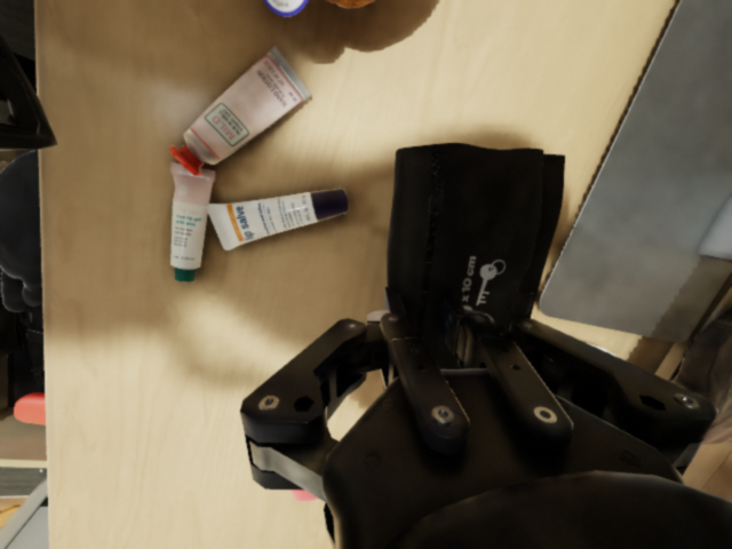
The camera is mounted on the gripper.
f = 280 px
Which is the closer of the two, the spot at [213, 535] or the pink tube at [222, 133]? the pink tube at [222, 133]
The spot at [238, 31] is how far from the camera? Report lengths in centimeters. 15.1 centimeters
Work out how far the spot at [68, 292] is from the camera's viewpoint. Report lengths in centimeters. 17.3 centimeters
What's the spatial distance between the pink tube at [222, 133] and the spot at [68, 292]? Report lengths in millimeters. 139 millimeters
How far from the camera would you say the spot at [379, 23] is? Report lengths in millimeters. 162 millimeters
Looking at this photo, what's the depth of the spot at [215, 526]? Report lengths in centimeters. 25.9 centimeters
